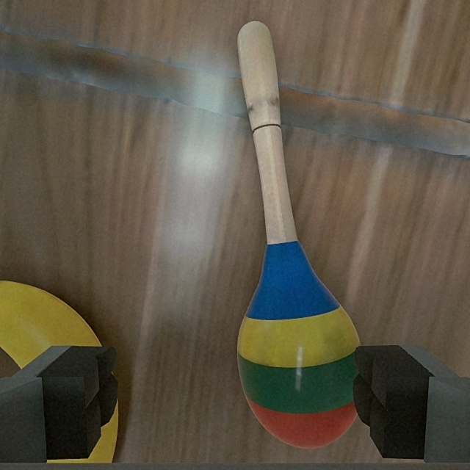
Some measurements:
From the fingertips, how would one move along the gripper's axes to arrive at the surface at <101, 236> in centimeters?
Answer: Go 7.1 cm left, 2.5 cm up and 9.1 cm forward.
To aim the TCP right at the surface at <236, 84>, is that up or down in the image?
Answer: Go up.
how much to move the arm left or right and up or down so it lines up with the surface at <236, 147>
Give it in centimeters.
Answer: 0.1 cm right and 7.1 cm up to line up with the surface at <236, 147>.
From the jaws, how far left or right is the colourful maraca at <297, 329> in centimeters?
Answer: For the colourful maraca at <297, 329>: 2.4 cm right.
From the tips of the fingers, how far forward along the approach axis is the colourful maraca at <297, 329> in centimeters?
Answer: Around 4.3 cm to go.
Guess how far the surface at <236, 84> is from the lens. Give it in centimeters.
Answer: I'd estimate 16.3 cm.
